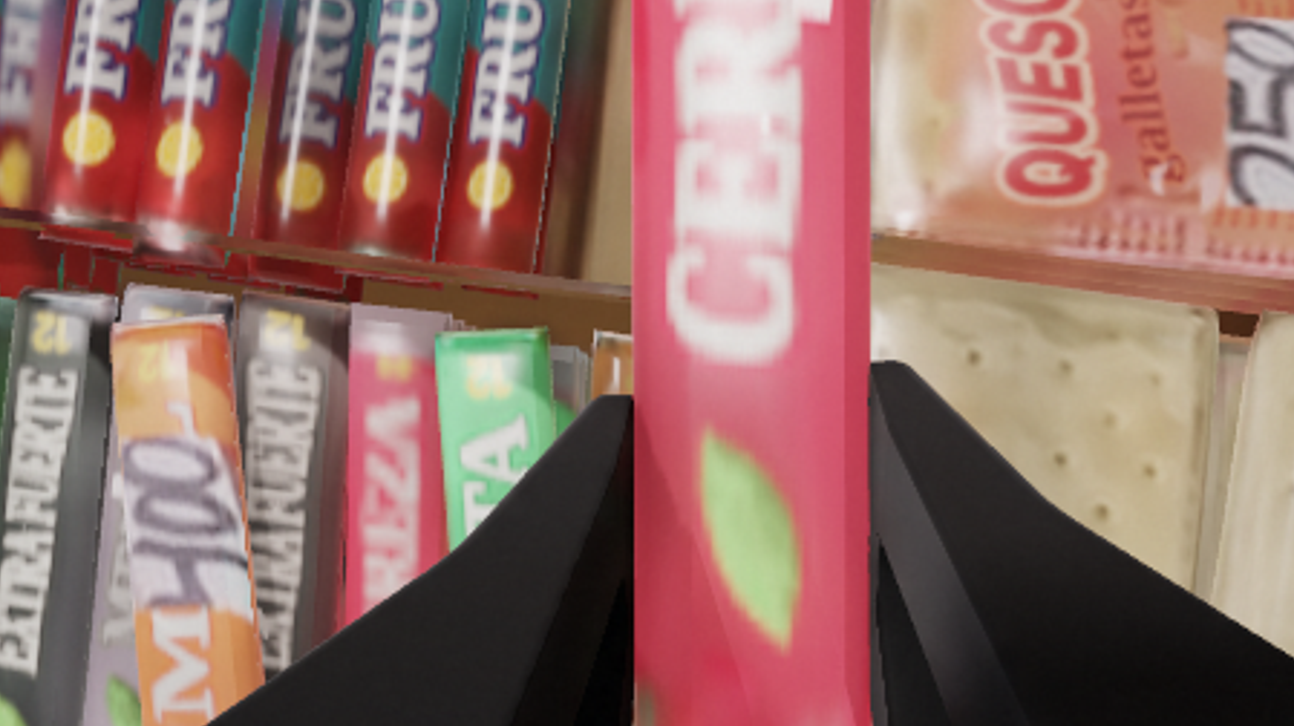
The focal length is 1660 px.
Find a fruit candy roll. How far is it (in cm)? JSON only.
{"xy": [321, 93], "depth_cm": 29.6}
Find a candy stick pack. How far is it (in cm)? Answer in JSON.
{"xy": [762, 367], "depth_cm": 12.3}
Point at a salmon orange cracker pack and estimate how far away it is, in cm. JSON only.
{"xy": [1185, 154], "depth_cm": 27.1}
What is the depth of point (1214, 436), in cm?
29.4
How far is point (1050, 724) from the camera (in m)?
0.07
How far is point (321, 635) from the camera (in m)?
0.27
